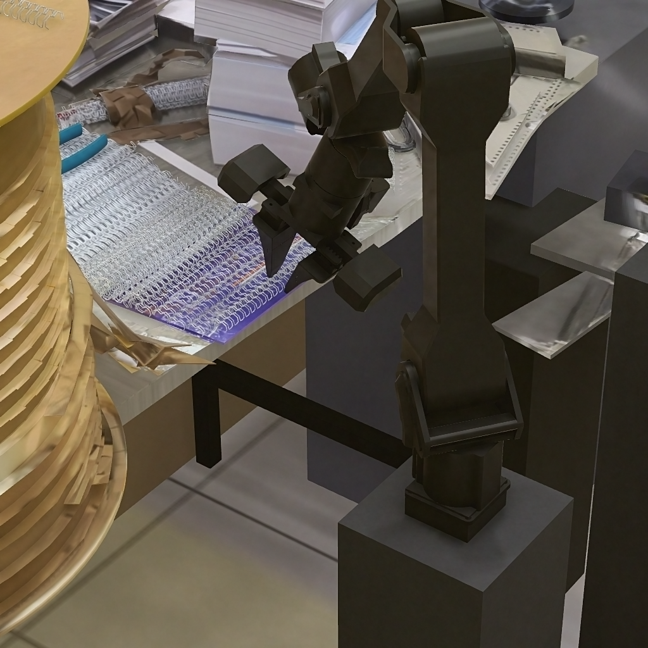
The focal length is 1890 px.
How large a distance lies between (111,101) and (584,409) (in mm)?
854

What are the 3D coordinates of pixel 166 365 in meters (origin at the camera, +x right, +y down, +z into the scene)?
(-0.143, 0.038, 1.720)

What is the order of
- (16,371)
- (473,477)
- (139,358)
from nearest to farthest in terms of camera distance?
(16,371), (473,477), (139,358)

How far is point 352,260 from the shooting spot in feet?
5.612

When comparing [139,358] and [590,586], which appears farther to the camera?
[590,586]

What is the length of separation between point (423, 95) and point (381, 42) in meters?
0.133

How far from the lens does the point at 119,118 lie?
205.8cm

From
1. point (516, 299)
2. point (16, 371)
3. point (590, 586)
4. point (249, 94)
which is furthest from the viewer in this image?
point (516, 299)

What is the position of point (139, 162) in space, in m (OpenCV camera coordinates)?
(-0.191, -0.167, 1.964)

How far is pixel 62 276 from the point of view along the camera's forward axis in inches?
58.32

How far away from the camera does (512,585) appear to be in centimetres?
152.2

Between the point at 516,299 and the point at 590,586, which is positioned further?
the point at 516,299

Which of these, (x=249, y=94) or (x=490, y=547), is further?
(x=249, y=94)

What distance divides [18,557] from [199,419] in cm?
150.1

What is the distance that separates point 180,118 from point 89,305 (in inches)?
22.85

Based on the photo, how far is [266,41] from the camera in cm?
191.4

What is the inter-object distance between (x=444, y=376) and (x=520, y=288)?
87.6 centimetres

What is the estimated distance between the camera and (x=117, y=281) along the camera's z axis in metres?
1.819

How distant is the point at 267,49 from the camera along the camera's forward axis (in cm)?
191.8

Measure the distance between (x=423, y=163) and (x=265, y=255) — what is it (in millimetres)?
381

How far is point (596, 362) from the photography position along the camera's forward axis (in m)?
2.544

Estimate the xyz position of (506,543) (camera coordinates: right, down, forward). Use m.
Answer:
(0.147, 0.177, 1.523)

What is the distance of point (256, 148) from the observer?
5.760 ft
